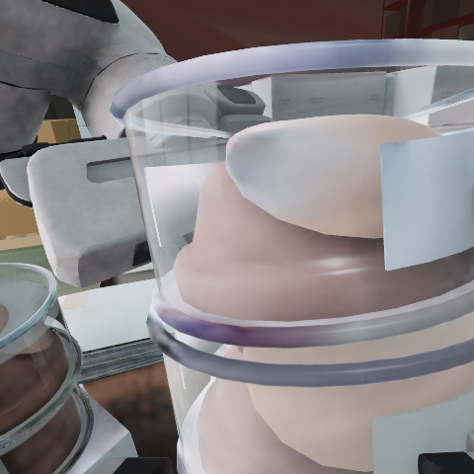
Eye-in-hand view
Relative to the jaws, the side-to-side position of point (x=30, y=65) is 0.150 metres to the left.
From the fingertips, the distance to point (x=106, y=9) comes to 0.265 metres.
The lateral shift required before the jaws line up with point (x=8, y=36) is 0.147 metres to the left.
